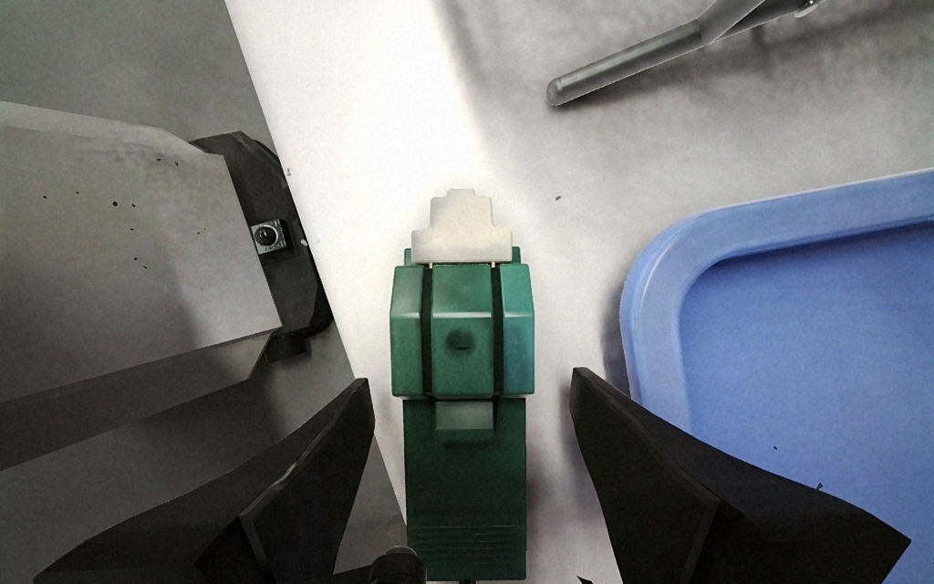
Shift needed to aim at the grey mesh rack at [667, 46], excluding any forward motion?
Right: 7 cm / up: 12 cm
How far do I shift left or right to line up with the point at [635, 276]?
Right: 6 cm
What is the depth gap between the gripper fingertips and the grey mesh rack, along the approach direction only?
4 cm
how far from the point at [765, 220] are the gripper tips right now
11 cm
how should the end effector move to reach the point at [464, 197], relative to itself
Left: 0 cm / up: 7 cm / forward: 1 cm
Please tell me how far I should go up or down in the gripper frame to center on the point at [635, 276].
Up: 4 cm
